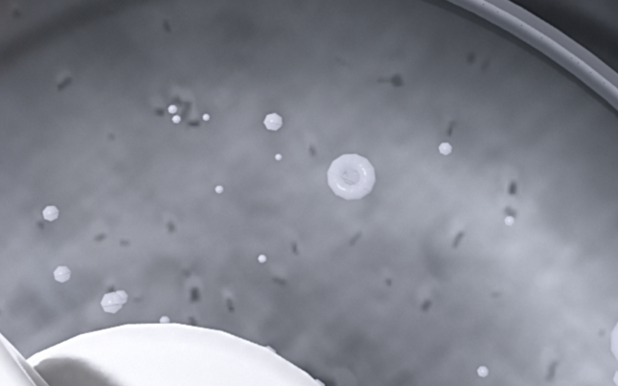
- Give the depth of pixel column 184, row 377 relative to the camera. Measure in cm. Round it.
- 12 centimeters.
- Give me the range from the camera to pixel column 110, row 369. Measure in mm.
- Approximately 116 millimeters.
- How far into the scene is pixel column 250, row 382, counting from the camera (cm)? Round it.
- Depth: 12 centimeters.
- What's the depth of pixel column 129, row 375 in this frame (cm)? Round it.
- The camera is 12 centimeters from pixel column 129, row 375.
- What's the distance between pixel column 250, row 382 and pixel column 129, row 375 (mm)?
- Approximately 13 millimeters.
